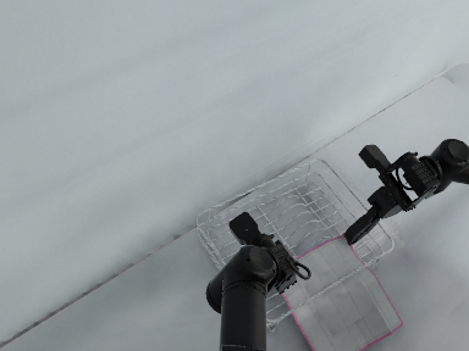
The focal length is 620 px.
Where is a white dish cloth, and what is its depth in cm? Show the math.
Pixel: (373, 318)
Edge pixels: (309, 344), (387, 296)
Apparent size = √((387 − 309)² + (344 − 296)²) = 92 px
True size ≈ 21.9 cm
Distance = focal length × true size / apparent size = 620 × 21.9 / 92 = 147.6 cm
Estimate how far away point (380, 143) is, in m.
1.87
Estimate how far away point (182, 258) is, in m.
1.48
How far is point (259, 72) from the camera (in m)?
1.24
